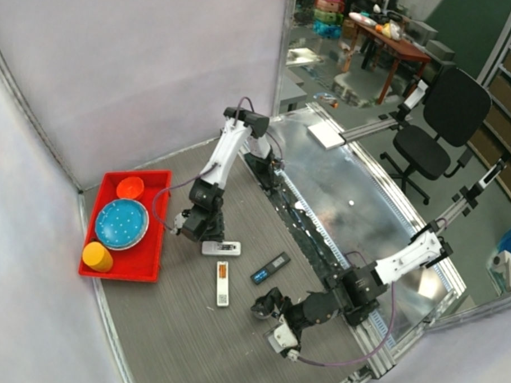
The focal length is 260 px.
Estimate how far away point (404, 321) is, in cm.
77.1
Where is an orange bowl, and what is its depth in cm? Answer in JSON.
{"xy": [135, 189], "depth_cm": 102.8}
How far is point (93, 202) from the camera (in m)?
1.007
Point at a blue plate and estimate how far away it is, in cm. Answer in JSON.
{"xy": [115, 219], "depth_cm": 91.2}
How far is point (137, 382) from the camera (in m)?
0.673
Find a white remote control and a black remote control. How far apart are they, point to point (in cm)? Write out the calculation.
White remote control: pixel (214, 249), depth: about 89.3 cm
Black remote control: pixel (278, 265), depth: about 87.5 cm
Offset in the image plane: about 22.6 cm
Depth offset = 89.3 - 87.5 = 1.8 cm
Straight-line distance = sqrt(offset in the image plane^2 + depth offset^2) = sqrt(22.6^2 + 1.8^2) = 22.7 cm
